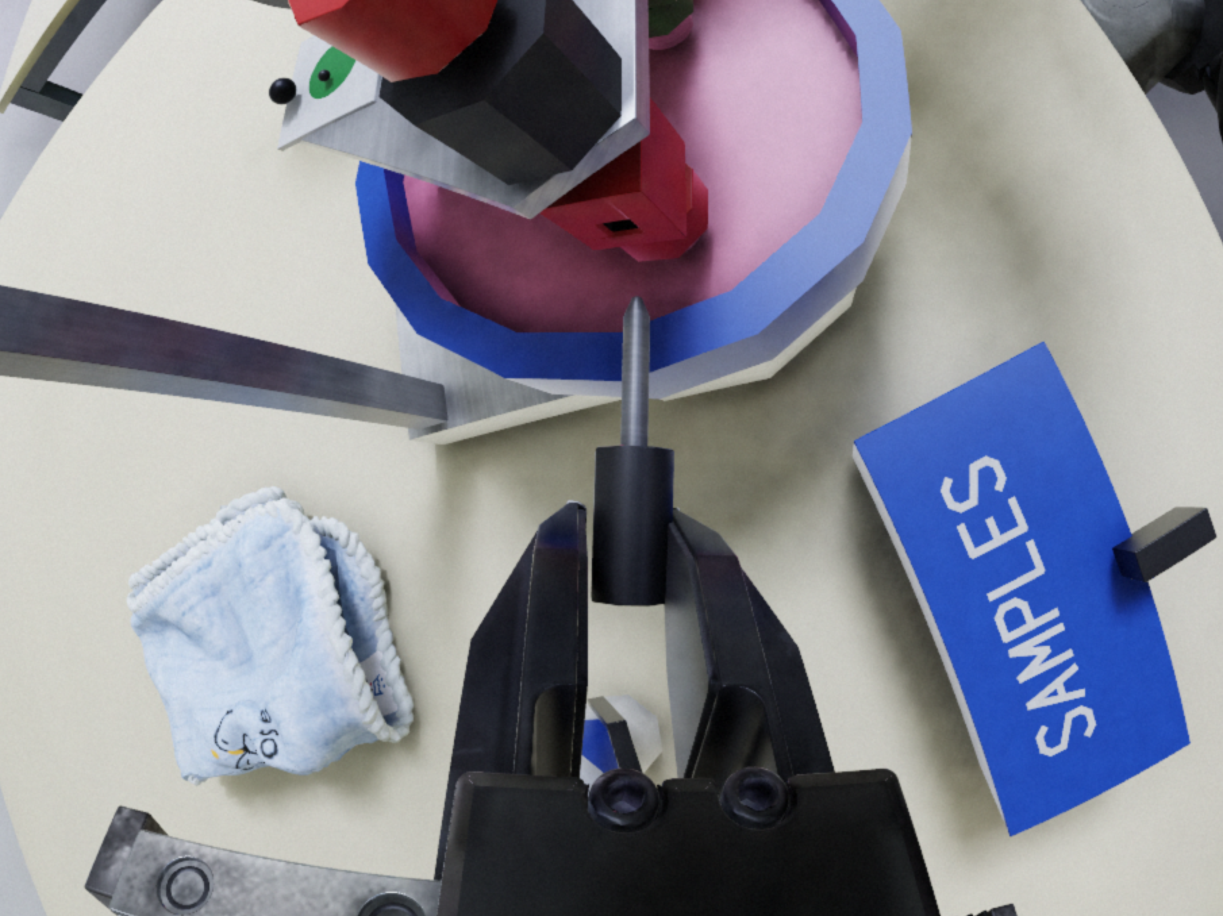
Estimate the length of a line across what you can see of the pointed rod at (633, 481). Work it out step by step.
Real size ~ 5.7 cm
Endpoints: (630, 606), (639, 297)
Apparent size = sqrt((639 - 630)**2 + (606 - 297)**2) = 309 px
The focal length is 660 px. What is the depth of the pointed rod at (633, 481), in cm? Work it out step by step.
Depth = focal length * real size / apparent size = 660 * 5.7 / 309 = 12.2 cm
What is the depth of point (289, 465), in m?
0.299
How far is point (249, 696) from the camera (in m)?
0.252
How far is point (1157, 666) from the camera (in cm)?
12.0
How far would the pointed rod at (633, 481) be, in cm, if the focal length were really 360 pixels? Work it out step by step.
Depth = focal length * real size / apparent size = 360 * 5.7 / 309 = 6.6 cm
